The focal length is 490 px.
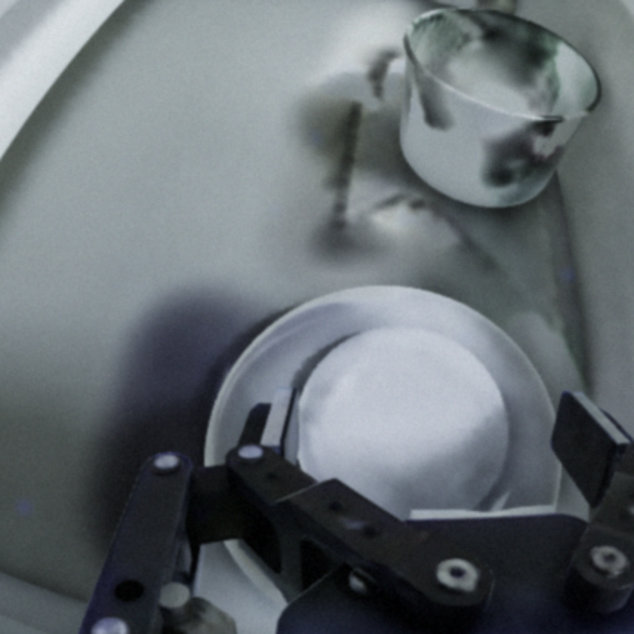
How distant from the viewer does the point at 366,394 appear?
165 mm

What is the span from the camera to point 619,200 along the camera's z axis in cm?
19.6

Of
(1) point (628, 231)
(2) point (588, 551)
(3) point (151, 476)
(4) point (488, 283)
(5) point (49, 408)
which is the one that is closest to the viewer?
(2) point (588, 551)

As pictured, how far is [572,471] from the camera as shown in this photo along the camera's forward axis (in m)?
0.132

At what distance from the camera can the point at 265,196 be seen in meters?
0.268

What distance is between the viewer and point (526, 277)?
241 millimetres

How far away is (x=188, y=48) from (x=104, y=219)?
17.9cm

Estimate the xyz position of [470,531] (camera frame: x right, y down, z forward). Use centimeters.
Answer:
(2.8, 3.9, 8.1)

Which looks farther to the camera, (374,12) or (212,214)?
(374,12)

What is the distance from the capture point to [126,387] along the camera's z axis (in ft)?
0.713

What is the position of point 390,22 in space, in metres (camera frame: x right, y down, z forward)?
(0.058, -0.247, 0.359)

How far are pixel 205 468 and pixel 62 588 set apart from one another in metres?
0.136

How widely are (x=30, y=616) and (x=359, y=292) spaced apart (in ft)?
0.630

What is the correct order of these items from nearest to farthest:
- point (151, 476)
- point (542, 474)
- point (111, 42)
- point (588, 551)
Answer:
1. point (588, 551)
2. point (151, 476)
3. point (542, 474)
4. point (111, 42)

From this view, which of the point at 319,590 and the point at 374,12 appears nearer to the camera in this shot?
the point at 319,590

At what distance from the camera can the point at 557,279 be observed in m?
0.241

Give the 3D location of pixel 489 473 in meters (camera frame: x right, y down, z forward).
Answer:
(0.056, 0.051, 0.149)

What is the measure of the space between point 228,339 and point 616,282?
0.183 meters

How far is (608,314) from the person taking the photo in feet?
0.662

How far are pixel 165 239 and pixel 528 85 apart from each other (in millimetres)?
237

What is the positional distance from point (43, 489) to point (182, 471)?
0.144 metres

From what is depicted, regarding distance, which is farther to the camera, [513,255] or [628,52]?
[513,255]

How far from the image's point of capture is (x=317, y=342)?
0.597ft
